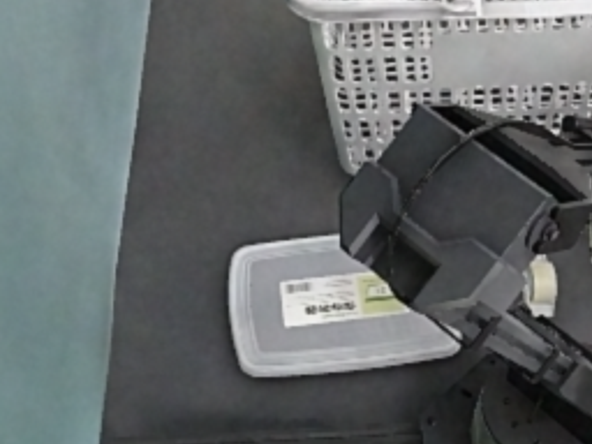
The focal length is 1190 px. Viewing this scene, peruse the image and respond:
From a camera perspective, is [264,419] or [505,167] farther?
[264,419]

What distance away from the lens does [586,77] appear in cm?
107.3

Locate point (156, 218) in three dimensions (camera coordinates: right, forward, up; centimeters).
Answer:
(-13.7, 119.2, 0.3)

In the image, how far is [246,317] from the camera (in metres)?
1.091

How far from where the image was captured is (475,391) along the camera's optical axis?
3.233ft

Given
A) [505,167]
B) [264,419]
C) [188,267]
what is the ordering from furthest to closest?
[188,267], [264,419], [505,167]

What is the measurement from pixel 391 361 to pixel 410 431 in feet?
0.253

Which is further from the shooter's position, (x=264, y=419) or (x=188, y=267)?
(x=188, y=267)

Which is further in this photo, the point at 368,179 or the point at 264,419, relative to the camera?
the point at 264,419

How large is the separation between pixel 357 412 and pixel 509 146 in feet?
1.528

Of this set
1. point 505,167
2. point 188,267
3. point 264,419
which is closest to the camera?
point 505,167

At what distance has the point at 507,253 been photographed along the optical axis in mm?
561

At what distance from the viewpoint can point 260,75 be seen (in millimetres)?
1326

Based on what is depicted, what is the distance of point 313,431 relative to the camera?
99.3 centimetres

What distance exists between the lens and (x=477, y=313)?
2.089ft

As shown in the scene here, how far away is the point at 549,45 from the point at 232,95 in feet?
1.291

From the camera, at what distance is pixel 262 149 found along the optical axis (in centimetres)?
124.9

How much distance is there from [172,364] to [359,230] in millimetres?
513

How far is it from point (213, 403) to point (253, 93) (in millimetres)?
399

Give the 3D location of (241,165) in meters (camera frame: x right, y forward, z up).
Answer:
(-0.055, 1.235, 0.058)

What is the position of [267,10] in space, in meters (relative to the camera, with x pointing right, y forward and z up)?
(-0.032, 1.400, 0.244)

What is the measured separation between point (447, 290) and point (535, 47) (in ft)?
1.747

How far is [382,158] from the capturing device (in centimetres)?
60.6
